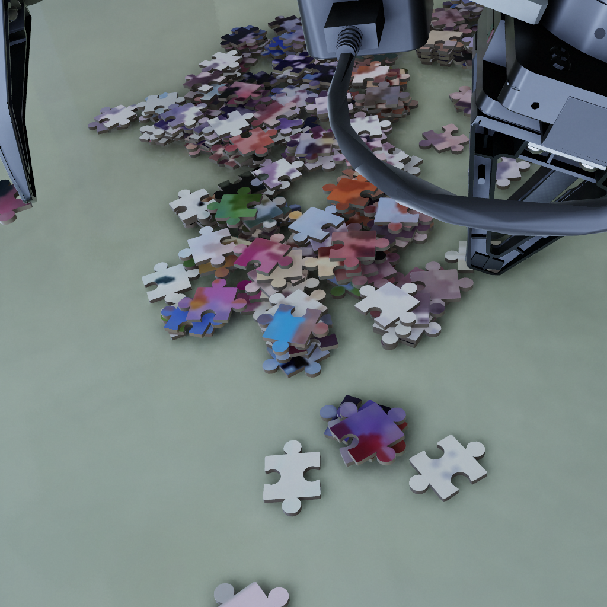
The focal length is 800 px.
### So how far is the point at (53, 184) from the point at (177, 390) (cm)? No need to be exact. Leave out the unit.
17

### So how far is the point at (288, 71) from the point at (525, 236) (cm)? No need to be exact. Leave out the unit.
21

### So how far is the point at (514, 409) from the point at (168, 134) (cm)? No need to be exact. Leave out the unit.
24

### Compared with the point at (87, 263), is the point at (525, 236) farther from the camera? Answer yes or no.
no

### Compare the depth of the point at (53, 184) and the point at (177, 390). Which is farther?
point at (53, 184)

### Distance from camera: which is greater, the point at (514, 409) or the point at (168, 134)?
point at (168, 134)

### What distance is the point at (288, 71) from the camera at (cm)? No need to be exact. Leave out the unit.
45

